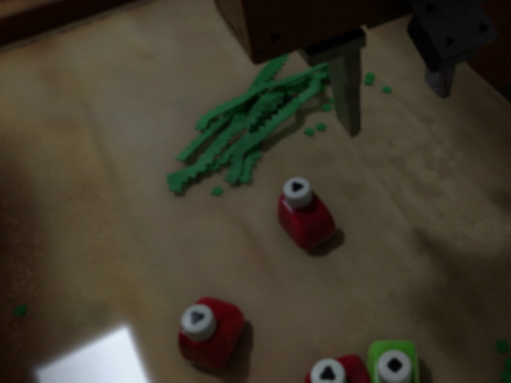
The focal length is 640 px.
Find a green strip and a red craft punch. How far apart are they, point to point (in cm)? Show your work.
Green strip: at (200, 141), depth: about 42.1 cm
Red craft punch: at (303, 229), depth: about 35.5 cm
Difference across the image: about 8.7 cm
Depth difference = 42.1 - 35.5 = 6.6 cm
Straight-line distance = sqrt(difference across the image^2 + depth difference^2) = sqrt(8.7^2 + 6.6^2) = 10.9 cm
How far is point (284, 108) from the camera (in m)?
0.428
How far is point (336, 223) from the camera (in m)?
0.378
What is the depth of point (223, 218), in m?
0.384
